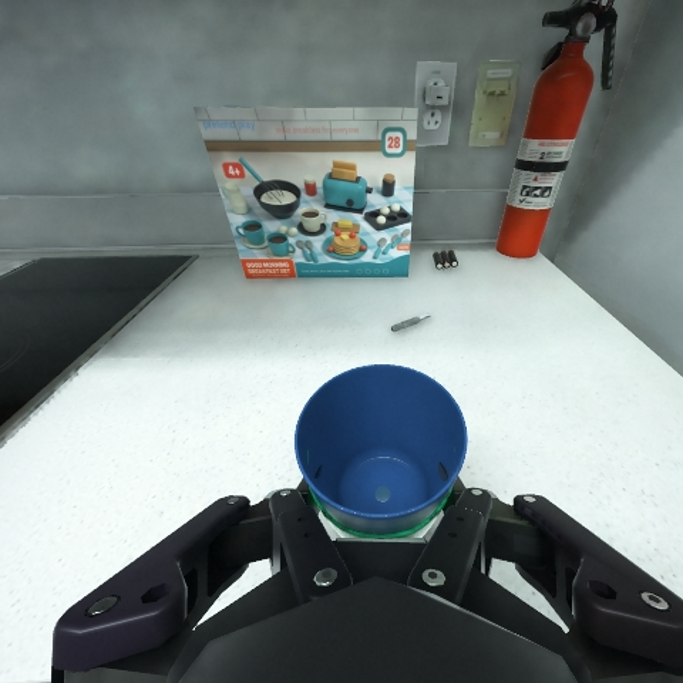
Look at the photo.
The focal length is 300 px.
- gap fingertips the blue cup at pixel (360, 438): 0.028 metres
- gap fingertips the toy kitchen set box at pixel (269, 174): 0.429 metres
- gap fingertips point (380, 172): 0.400 metres
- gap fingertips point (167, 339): 0.366 metres
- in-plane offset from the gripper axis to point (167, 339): left 0.283 metres / up 0.091 metres
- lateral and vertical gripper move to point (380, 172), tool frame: left 0.004 metres / up 0.327 metres
